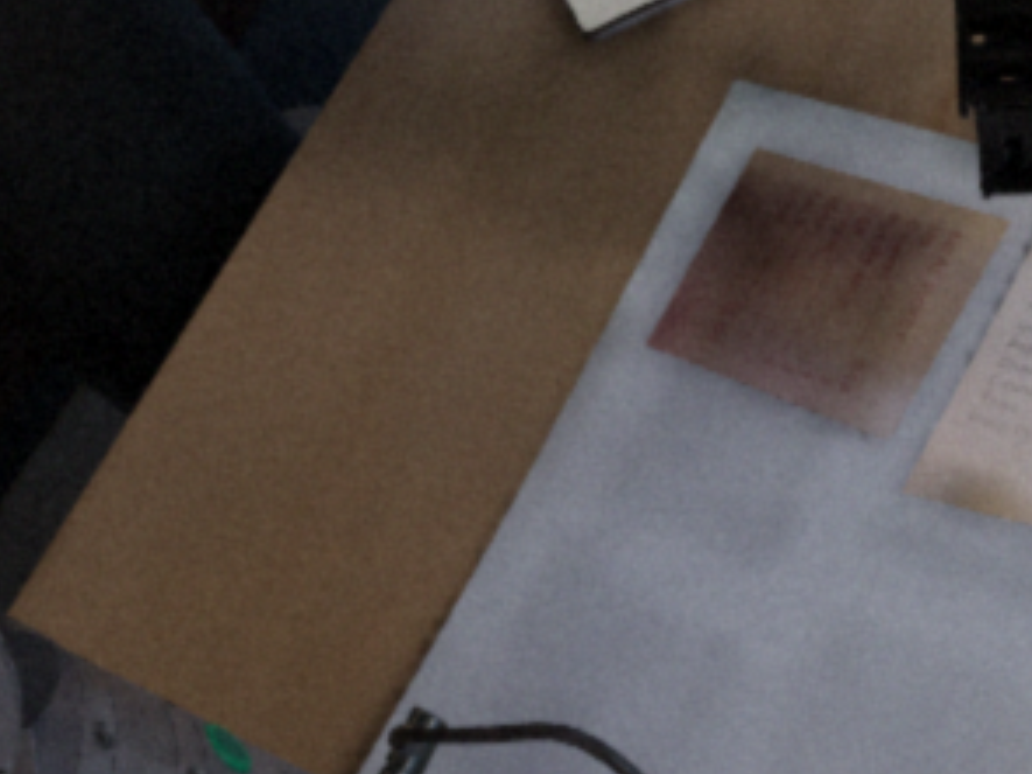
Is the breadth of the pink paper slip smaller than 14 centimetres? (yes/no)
Yes
